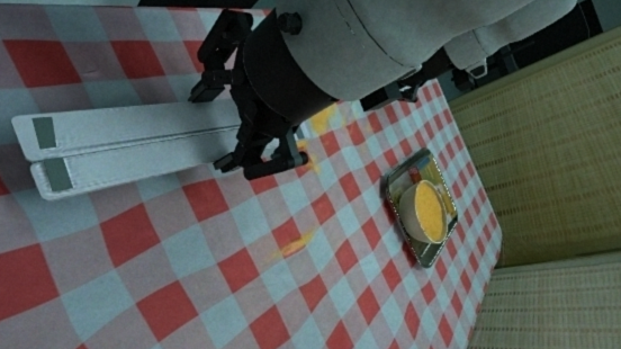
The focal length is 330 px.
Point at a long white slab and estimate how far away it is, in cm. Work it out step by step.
Pixel: (188, 132)
Edges: (124, 107), (131, 182)
Span in pixels = √((131 − 124)² + (182 − 107)²) = 75 px
True span ≈ 6.5 cm
Distance from the camera = focal length × true span ÷ span in pixels = 330 × 6.5 ÷ 75 = 28.6 cm
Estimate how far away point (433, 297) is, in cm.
65.8
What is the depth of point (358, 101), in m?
0.65
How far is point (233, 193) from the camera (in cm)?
40.0
